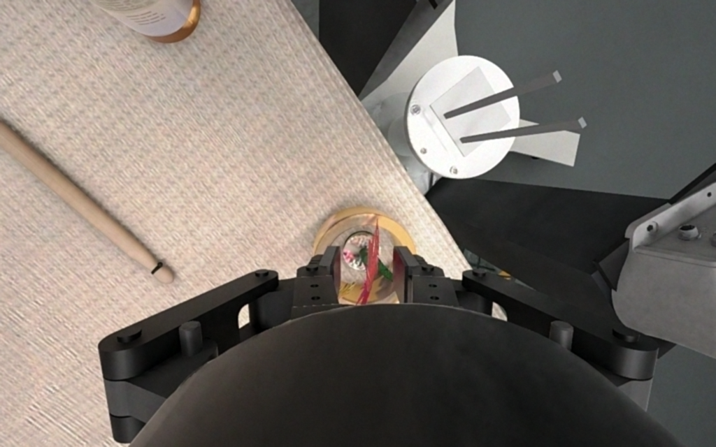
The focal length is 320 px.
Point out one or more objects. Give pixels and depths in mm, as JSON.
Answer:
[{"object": "wooden drumstick", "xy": [61, 190], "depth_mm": 276}, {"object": "yellow tape roll", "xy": [399, 234], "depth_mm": 286}]

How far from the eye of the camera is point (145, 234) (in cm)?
30.5

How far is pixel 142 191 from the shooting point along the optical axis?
29.8cm

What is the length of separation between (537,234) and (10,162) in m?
0.64

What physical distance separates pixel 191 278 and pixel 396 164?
0.24 meters

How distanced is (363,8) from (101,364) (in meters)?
0.45

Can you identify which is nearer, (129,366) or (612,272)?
(129,366)

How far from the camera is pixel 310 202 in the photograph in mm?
317

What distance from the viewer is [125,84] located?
0.28m

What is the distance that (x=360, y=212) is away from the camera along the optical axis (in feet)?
0.93

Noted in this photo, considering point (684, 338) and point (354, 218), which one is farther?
point (684, 338)

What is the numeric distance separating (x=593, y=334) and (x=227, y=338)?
3.94 inches

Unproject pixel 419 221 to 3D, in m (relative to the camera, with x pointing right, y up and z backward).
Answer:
(0.065, 0.002, -0.335)

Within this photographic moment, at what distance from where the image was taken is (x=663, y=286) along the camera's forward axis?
333mm

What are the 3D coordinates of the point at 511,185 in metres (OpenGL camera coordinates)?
(0.339, 0.084, -0.698)

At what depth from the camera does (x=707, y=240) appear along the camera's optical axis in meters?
0.33

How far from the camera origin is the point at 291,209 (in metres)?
0.32

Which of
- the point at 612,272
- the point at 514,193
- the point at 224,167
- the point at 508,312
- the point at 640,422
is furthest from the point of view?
the point at 514,193
